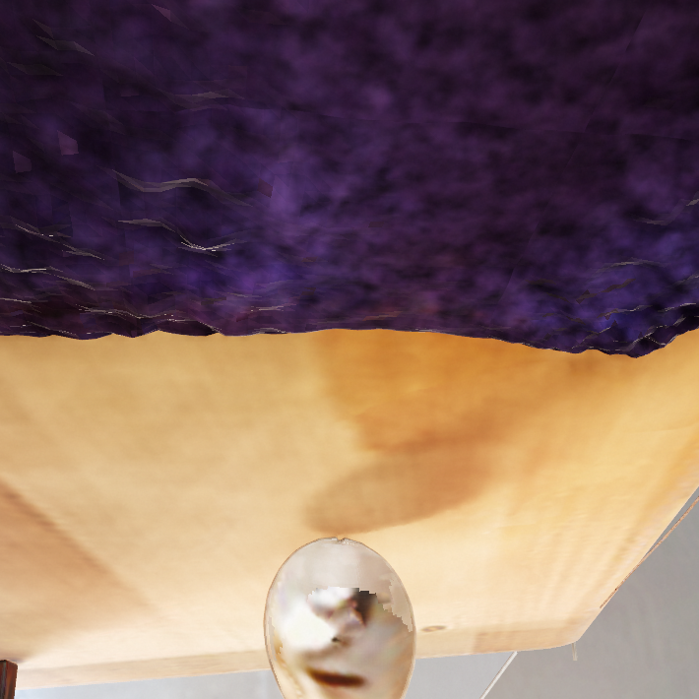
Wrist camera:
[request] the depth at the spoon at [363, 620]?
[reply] 0.189 m.
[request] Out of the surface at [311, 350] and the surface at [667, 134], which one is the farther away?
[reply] The surface at [311, 350].
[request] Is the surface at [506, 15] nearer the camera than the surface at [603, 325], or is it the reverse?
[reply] The surface at [506, 15].
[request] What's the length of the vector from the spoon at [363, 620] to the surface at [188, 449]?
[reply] 0.064 m.
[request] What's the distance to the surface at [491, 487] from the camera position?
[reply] 0.175 m.
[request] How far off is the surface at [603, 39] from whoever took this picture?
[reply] 0.063 m.
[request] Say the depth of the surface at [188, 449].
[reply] 0.150 m.
